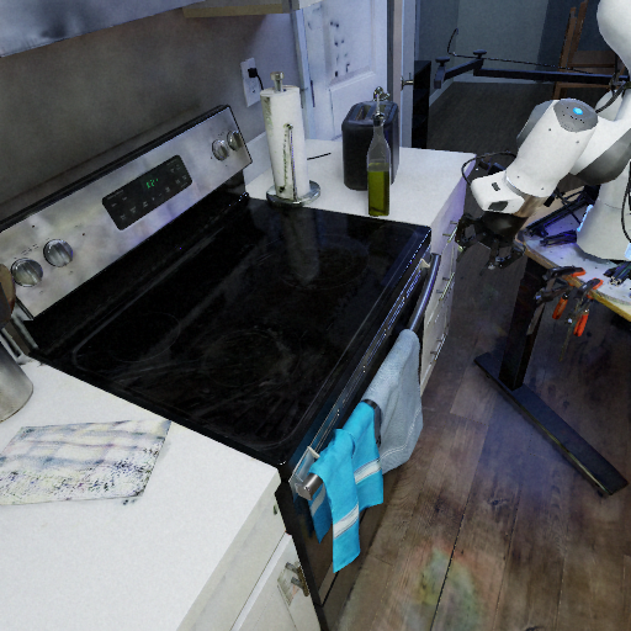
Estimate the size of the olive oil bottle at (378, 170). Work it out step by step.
Actual size ≈ 23.0 cm
Opposite edges: (378, 127), (378, 216)
Size in pixels = 216 - 127 = 89 px
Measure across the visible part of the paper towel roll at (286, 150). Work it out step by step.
Actual size ≈ 28.4 cm
Opposite edges: (279, 93), (292, 198)
Size in pixels = √((292 - 279)² + (198 - 93)²) = 106 px
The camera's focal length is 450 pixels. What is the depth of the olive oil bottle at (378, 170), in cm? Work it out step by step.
Depth = focal length · actual size / size in pixels = 450 · 23.0 / 89 = 116.3 cm
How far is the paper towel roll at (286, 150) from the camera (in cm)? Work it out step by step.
Depth = focal length · actual size / size in pixels = 450 · 28.4 / 106 = 120.6 cm
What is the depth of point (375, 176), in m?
1.17
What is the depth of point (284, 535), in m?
0.84
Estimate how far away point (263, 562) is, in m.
0.78
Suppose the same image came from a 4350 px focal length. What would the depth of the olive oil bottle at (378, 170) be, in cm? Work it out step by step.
Depth = focal length · actual size / size in pixels = 4350 · 23.0 / 89 = 1124.2 cm
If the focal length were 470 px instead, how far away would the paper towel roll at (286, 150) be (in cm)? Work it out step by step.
Depth = focal length · actual size / size in pixels = 470 · 28.4 / 106 = 125.9 cm
